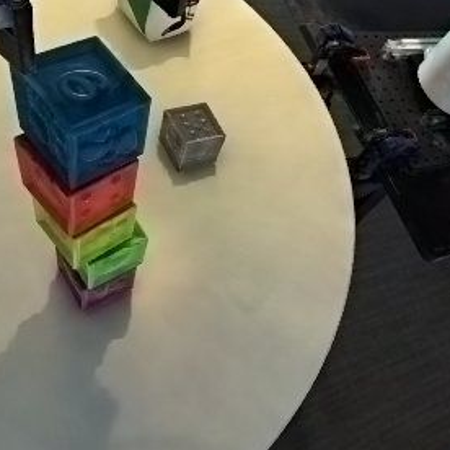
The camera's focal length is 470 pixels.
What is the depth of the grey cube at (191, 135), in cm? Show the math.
Real size ≈ 7.4 cm
Endpoints: (184, 106), (200, 166)
Size in pixels = √((200 − 184)² + (166 − 106)²) = 62 px
Depth = focal length × real size / size in pixels = 470 × 7.4 / 62 = 56.1 cm
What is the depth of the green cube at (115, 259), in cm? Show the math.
Real size ≈ 7.0 cm
Endpoints: (86, 285), (146, 234)
Size in pixels = √((146 − 86)² + (285 − 234)²) = 79 px
Depth = focal length × real size / size in pixels = 470 × 7.0 / 79 = 41.6 cm
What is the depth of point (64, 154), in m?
0.271
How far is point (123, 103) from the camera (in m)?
0.268
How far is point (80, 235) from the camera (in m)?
0.331
